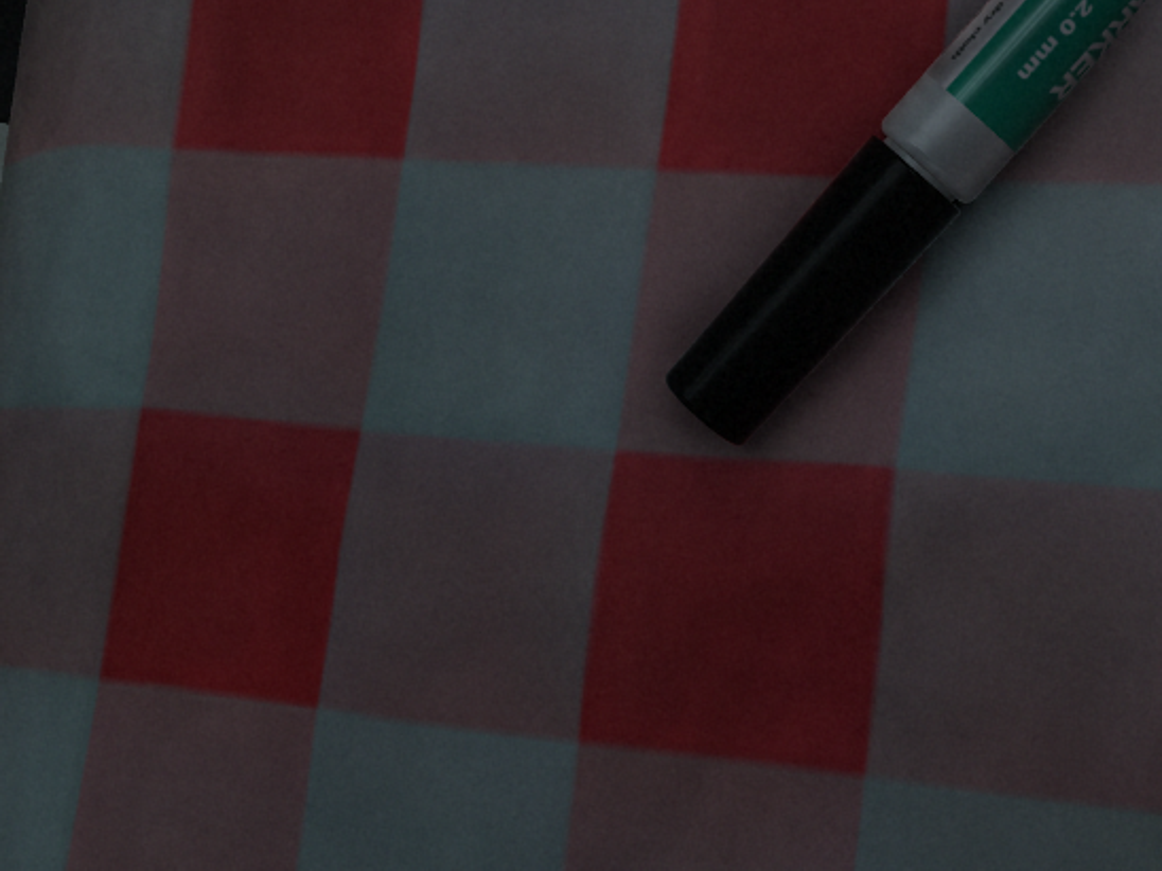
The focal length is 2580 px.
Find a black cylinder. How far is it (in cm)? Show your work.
Location: (813, 261)
Edge pixels: (697, 418), (917, 171)
Size in pixels = √((917 - 697)² + (418 - 171)²) = 331 px
True size ≈ 4.4 cm
Distance = focal length × true size / size in pixels = 2580 × 4.4 / 331 = 34.3 cm
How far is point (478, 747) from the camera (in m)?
0.356
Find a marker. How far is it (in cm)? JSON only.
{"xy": [940, 134], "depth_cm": 33.7}
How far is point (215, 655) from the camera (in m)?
0.376
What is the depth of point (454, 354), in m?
0.371
